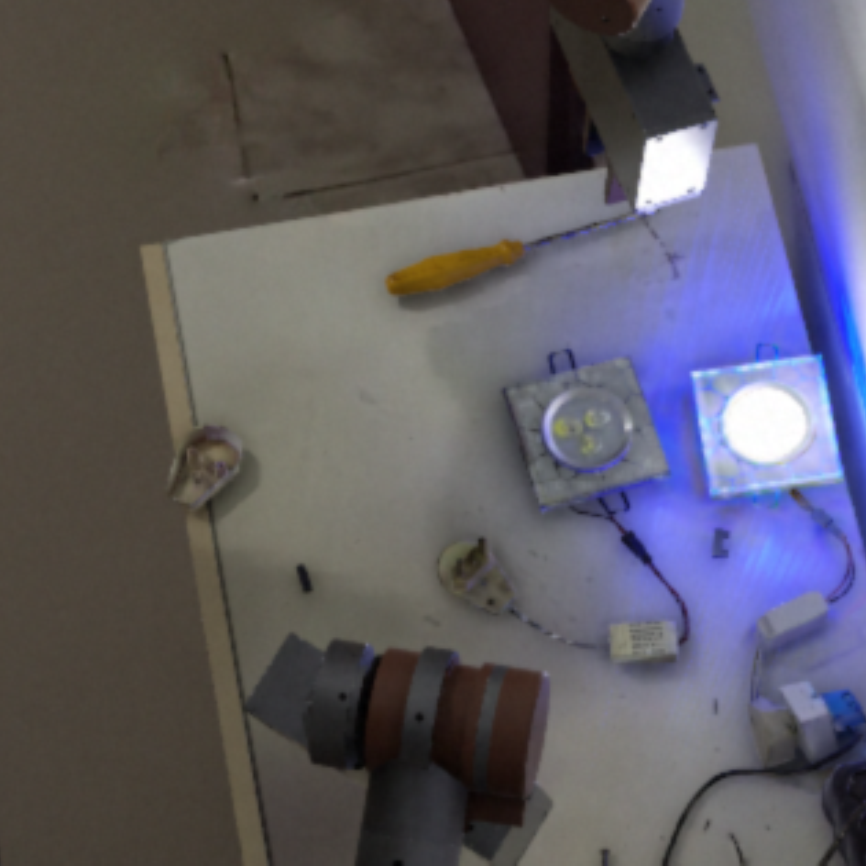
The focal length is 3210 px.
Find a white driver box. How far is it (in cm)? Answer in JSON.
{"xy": [644, 639], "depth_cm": 187.1}
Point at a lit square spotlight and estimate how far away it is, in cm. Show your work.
Location: (740, 413)
Endpoints: (701, 437), (832, 413)
Apparent size = sqrt((832 - 701)^2 + (437 - 413)^2) = 133 px
True size: about 8.1 cm
Depth = focal length * true size / apparent size = 3210 * 8.1 / 133 = 195.5 cm
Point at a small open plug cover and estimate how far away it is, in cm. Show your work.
Location: (213, 454)
Endpoints: (169, 497), (233, 433)
Apparent size = sqrt((233 - 169)^2 + (497 - 433)^2) = 91 px
True size: about 5.5 cm
Depth = focal length * true size / apparent size = 3210 * 5.5 / 91 = 194.0 cm
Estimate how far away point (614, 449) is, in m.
1.926
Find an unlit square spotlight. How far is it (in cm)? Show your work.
Location: (570, 452)
Endpoints: (522, 453), (648, 412)
Apparent size = sqrt((648 - 522)^2 + (453 - 412)^2) = 133 px
True size: about 8.1 cm
Depth = focal length * true size / apparent size = 3210 * 8.1 / 133 = 195.5 cm
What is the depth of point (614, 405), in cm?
193.9
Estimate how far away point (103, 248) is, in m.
2.836
